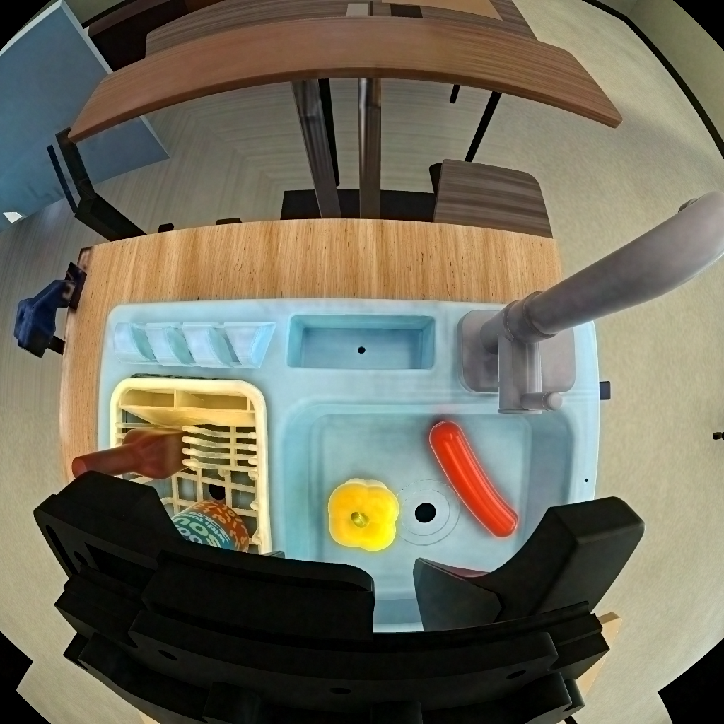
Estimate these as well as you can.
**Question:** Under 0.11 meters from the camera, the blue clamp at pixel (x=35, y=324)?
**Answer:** no

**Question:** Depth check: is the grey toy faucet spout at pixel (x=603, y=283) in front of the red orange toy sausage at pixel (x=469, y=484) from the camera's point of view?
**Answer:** yes

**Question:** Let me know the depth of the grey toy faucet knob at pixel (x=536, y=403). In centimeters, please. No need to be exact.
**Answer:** 13 centimeters from the camera.

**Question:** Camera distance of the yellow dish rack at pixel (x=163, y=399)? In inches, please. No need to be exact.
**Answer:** It's 9 inches away.

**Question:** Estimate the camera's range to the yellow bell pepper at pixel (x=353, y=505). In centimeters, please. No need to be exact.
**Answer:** Its depth is about 19 centimeters.

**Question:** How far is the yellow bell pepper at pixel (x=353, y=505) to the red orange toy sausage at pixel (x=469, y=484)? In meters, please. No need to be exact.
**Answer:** They're about 0.09 meters apart.

